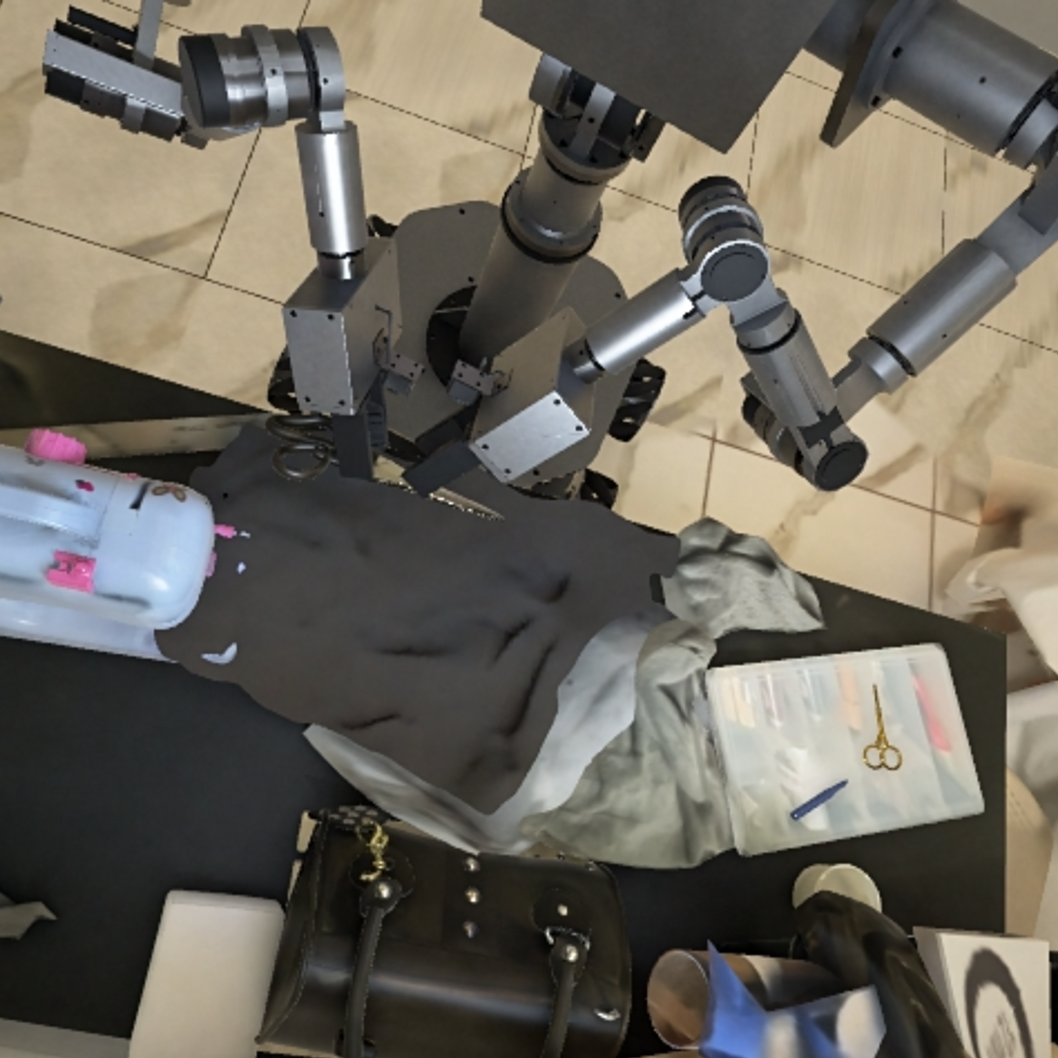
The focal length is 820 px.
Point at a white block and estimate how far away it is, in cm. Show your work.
Pixel: (213, 951)
Endpoints: (147, 972), (267, 997)
Size in the image = √((267 − 147)² + (997 − 972)²) = 123 px
Real size ≈ 9.7 cm
Distance = focal length × real size ÷ size in the image = 820 × 9.7 ÷ 123 = 64.7 cm
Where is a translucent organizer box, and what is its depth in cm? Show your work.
Pixel: (775, 751)
Endpoints: (827, 656), (859, 834)
Size in the image = √((859 − 827)² + (834 − 656)²) = 181 px
Real size ≈ 18.4 cm
Distance = focal length × real size ÷ size in the image = 820 × 18.4 ÷ 181 = 83.4 cm
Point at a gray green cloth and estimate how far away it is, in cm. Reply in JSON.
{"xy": [677, 771], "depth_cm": 81.7}
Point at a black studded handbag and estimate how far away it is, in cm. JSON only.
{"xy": [414, 925], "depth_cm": 62.8}
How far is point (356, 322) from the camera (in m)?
0.60
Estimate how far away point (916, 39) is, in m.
0.70
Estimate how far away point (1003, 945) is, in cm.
69.3
